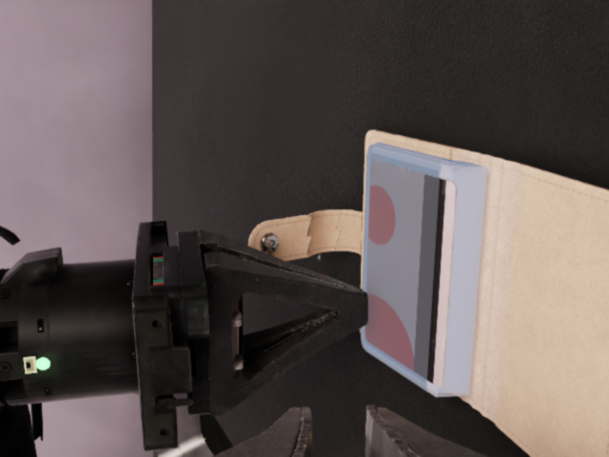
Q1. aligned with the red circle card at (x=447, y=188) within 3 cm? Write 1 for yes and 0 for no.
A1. 0

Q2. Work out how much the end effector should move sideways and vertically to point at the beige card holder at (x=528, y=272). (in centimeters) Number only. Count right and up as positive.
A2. [7.1, 1.5]

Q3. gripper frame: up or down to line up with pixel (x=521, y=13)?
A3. up

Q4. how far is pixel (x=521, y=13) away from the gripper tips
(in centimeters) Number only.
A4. 15.8

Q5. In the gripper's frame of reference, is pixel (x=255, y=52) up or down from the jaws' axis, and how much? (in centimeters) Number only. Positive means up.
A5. 7.9

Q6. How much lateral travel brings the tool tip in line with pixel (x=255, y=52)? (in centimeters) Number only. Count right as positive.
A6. -3.4

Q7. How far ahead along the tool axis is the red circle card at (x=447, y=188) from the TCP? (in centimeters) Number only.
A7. 10.3

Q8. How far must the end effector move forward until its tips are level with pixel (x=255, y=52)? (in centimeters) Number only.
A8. 27.4

